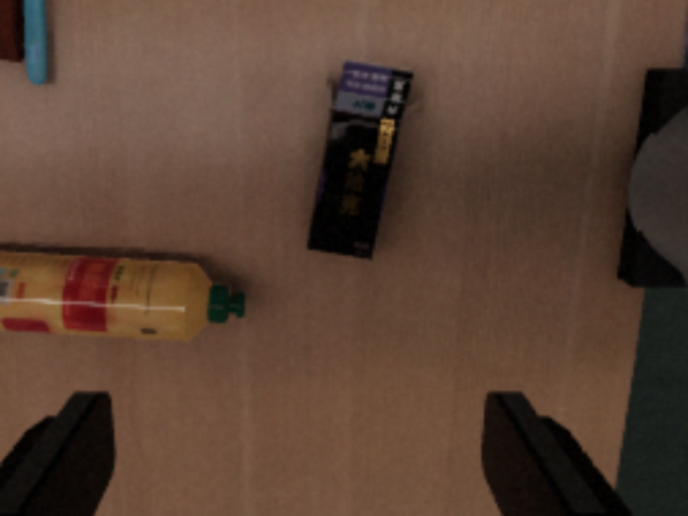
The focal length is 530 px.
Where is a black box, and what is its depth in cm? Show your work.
Pixel: (341, 188)
Edge pixels: (347, 254), (380, 62)
Size in pixels = sqrt((380 - 347)^2 + (254 - 62)^2) = 195 px
Real size ≈ 14.3 cm
Distance = focal length * real size / size in pixels = 530 * 14.3 / 195 = 38.9 cm
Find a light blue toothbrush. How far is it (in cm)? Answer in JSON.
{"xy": [33, 17], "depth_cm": 38.6}
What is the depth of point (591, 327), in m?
0.46
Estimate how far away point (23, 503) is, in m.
0.09
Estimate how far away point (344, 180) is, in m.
0.39
